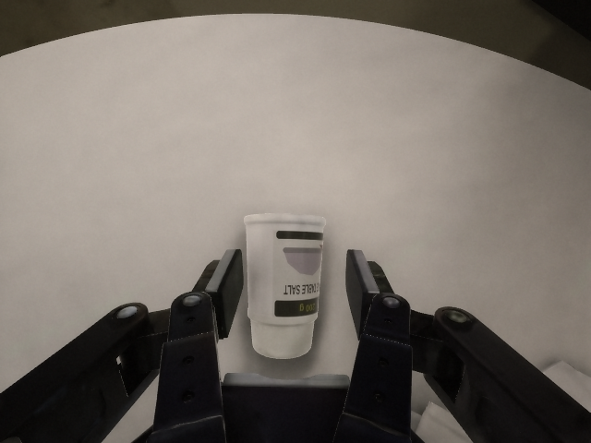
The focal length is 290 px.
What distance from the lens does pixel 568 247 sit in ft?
0.590

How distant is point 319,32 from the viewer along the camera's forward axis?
0.668ft

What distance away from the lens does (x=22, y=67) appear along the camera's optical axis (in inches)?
7.69

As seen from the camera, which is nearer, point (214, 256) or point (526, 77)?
point (214, 256)

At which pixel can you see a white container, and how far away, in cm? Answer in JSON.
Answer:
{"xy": [277, 279], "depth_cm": 13.6}

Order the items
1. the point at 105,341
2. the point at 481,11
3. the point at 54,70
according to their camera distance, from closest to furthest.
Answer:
the point at 105,341
the point at 54,70
the point at 481,11

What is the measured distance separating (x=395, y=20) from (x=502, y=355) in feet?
4.207

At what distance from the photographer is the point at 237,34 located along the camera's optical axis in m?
0.202

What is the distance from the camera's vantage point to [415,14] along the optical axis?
3.472 feet

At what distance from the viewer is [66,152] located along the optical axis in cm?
18.5

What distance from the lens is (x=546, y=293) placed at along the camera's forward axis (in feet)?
0.573

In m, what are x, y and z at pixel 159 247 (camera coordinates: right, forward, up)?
(-0.083, 0.176, -0.016)

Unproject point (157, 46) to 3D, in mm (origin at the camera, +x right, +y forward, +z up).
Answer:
(-95, 200, 121)

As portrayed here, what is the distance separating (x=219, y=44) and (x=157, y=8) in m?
1.168

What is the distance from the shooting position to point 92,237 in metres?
0.176

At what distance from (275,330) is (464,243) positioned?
0.418 feet

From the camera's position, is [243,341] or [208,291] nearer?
[208,291]

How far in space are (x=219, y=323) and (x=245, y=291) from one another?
6.5cm
